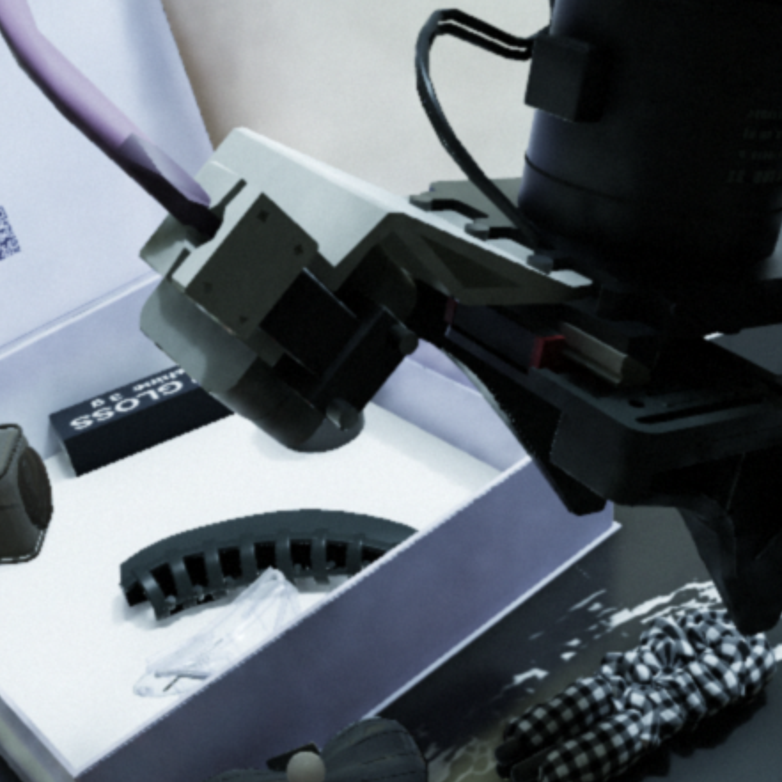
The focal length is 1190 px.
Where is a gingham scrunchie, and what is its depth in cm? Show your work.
Location: (602, 715)
Edge pixels: (603, 656), (656, 750)
Apparent size = √((656 - 603)² + (750 - 656)²) = 108 px
Actual size ≈ 3.4 cm
Depth = focal length · actual size / apparent size = 1190 · 3.4 / 108 = 37.5 cm
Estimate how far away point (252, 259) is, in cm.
18.4
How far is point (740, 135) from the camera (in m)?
0.23
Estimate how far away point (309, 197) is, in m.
0.21
